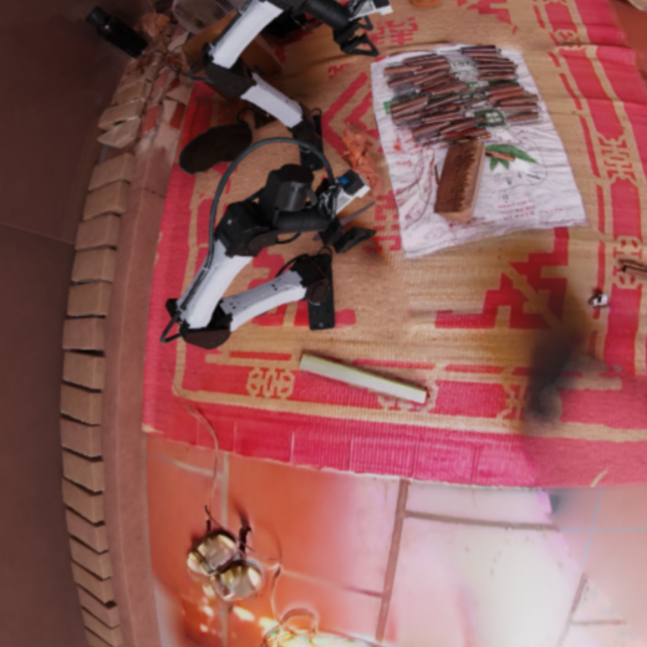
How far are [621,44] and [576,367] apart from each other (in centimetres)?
104.2

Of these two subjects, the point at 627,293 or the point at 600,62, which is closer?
the point at 627,293

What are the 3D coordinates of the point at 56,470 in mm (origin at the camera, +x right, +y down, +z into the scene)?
(-997, 535, 1141)

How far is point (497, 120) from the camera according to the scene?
0.884 metres

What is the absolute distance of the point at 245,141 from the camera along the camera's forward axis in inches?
44.20

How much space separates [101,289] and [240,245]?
0.779 meters

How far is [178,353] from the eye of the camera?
1.179m

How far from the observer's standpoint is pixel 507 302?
0.842m

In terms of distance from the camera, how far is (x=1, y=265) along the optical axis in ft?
3.166

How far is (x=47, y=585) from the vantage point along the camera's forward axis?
0.989m

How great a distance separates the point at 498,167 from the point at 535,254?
245 mm

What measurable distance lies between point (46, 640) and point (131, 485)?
2.857 feet

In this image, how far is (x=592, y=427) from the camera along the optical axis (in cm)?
73.0

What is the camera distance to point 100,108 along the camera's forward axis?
125.2cm

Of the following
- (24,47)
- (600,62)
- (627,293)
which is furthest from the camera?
(24,47)

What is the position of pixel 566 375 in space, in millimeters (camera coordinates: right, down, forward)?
(559, 112, 770)

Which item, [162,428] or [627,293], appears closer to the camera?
[627,293]

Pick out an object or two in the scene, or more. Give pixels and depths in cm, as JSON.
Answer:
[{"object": "brown block", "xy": [464, 179], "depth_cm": 83.8}, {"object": "reddish brown figurine", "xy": [355, 144], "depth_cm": 76.6}, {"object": "black flask", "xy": [127, 46], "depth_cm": 117.9}, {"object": "white sack sheet", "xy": [497, 190], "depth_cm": 87.1}]
